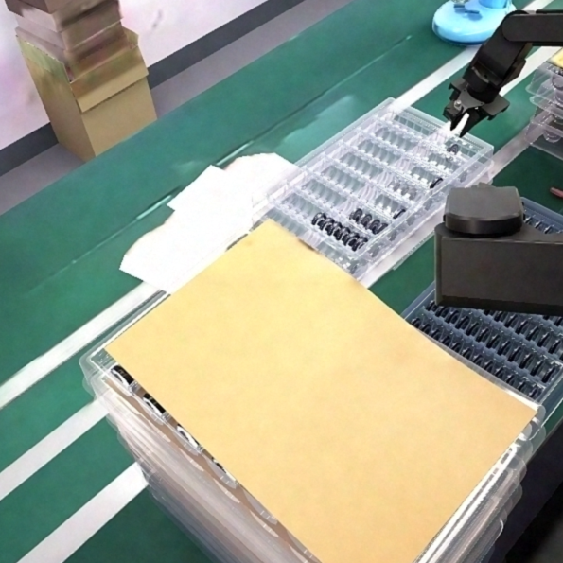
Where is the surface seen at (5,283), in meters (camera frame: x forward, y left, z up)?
(1.324, 0.536, -0.004)

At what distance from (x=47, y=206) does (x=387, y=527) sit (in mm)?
1111

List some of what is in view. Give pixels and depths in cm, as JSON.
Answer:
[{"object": "cardboard sheet", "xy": [256, 319], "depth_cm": 74.8}, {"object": "clear tray", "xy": [426, 234], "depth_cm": 130.5}]

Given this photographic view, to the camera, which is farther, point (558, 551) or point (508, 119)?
point (508, 119)

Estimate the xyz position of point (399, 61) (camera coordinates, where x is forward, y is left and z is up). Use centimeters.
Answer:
(170.6, -29.7, 55.1)

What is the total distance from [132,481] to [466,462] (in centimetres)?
58.1

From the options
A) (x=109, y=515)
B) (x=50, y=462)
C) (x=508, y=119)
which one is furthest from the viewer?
(x=508, y=119)

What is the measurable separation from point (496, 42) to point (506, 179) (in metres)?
0.330

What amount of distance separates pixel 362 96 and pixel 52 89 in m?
1.405

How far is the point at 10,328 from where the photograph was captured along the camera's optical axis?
1.249 metres

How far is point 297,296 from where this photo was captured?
76.4cm

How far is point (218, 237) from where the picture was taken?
1.354 meters

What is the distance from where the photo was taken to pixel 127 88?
256.8 cm

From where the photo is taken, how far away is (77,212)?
1.440 meters

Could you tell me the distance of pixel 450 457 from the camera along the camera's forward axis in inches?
25.03

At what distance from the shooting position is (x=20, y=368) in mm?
1190

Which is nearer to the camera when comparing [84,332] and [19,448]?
[19,448]

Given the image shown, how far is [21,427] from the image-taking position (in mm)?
1113
